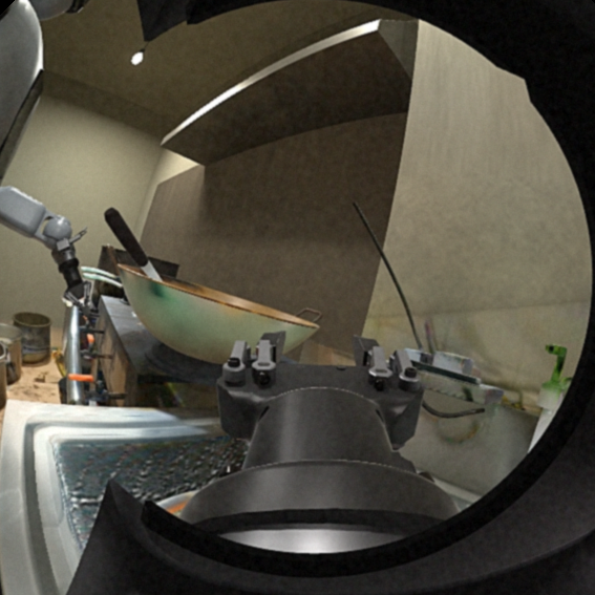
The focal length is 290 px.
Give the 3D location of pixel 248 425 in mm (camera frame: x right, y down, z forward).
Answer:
(-20, 50, 106)

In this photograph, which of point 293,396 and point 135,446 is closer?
point 293,396

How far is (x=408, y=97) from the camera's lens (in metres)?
0.84

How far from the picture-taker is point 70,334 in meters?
0.70

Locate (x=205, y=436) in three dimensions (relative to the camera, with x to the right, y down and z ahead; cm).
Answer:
(-14.6, 21.5, 40.6)

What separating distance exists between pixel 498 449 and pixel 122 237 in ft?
2.15

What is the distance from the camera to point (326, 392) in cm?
8.9

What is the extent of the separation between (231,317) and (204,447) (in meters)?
0.22

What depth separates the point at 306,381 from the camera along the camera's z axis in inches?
4.93

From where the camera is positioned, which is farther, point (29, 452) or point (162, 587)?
point (29, 452)

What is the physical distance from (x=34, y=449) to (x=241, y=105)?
4.720ft

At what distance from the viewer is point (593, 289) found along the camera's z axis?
1.0 centimetres

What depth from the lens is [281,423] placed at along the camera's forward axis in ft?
0.25

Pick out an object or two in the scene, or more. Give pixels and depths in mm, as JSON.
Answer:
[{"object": "large wok", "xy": [186, 322], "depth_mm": 466}, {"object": "long metal rod", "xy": [72, 360], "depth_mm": 539}, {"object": "black-handled ladle", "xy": [131, 245], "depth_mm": 379}]

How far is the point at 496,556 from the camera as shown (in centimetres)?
1.0

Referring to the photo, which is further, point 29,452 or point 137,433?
point 137,433

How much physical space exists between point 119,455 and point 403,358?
0.38 metres

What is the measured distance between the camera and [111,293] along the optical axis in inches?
49.97
